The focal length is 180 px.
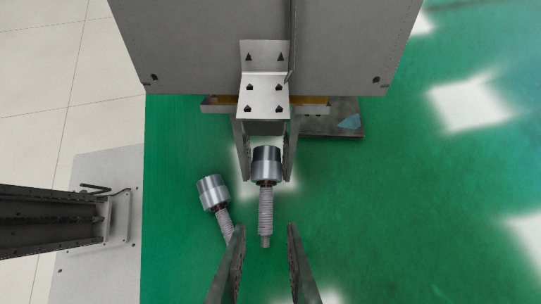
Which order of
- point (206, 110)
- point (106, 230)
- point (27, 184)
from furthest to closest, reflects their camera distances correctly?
point (27, 184), point (106, 230), point (206, 110)

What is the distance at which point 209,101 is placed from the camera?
0.13 metres

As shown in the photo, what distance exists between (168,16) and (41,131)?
1.65 metres

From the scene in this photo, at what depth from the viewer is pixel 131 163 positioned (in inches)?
26.63

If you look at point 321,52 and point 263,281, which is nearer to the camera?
point 321,52

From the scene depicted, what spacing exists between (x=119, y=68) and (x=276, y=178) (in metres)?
1.61

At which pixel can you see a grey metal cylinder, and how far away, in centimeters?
(212,200), 19.3 centimeters

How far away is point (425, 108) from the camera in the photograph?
0.883 ft

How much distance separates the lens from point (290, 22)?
0.09 meters

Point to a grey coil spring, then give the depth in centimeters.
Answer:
[265,197], 16.8 centimeters

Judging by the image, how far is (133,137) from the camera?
106.0 centimetres

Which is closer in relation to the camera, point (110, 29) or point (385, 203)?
point (385, 203)

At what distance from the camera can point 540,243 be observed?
0.683 ft

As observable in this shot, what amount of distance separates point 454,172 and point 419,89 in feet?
0.44

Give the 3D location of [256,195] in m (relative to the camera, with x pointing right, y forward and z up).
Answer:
(-0.017, 0.226, -0.056)

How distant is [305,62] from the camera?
0.342 ft

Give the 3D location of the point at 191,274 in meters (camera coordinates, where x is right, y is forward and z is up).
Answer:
(-0.088, 0.198, -0.135)

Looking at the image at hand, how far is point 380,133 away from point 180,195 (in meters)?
0.28

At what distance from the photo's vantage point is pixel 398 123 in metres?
0.26
